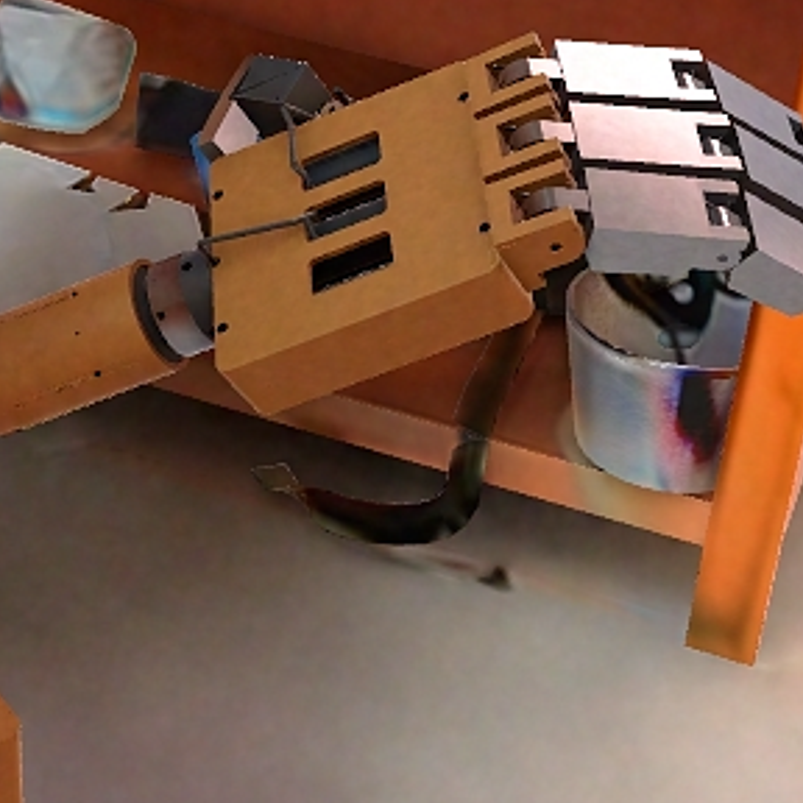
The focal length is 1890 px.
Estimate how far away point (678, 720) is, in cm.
151.8
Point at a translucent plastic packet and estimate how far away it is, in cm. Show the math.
Location: (37, 48)
Endpoints: (34, 127), (74, 8)
Size in pixels = √((74 − 34)² + (127 − 8)²) = 126 px
True size ≈ 12.6 cm
Distance = focal length × true size / size in pixels = 1890 × 12.6 / 126 = 189.0 cm
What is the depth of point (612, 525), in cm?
172.7
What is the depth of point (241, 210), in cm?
79.4
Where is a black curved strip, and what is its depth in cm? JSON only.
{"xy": [388, 528], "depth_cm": 163.6}
